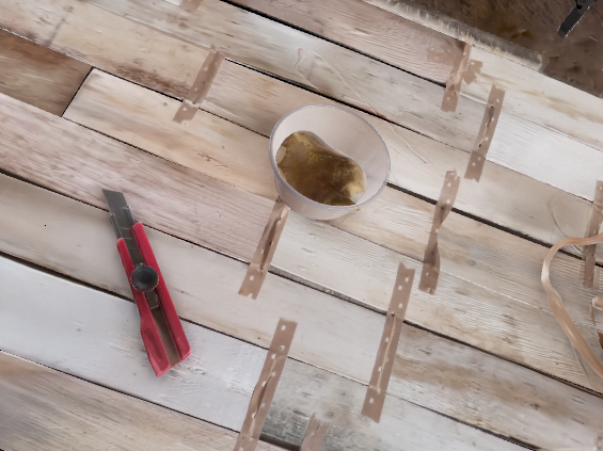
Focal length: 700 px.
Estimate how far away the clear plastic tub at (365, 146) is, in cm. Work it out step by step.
Actual span ≈ 11.5 cm
Opposite edges: (319, 103), (340, 217)
Apparent span = sqrt((340 - 319)^2 + (217 - 103)^2) = 116 px
Distance from the camera = focal length * actual span / apparent span = 700 * 11.5 / 116 = 69.4 cm
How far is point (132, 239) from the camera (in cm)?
63.8
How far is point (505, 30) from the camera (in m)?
2.103
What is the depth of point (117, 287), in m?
0.624
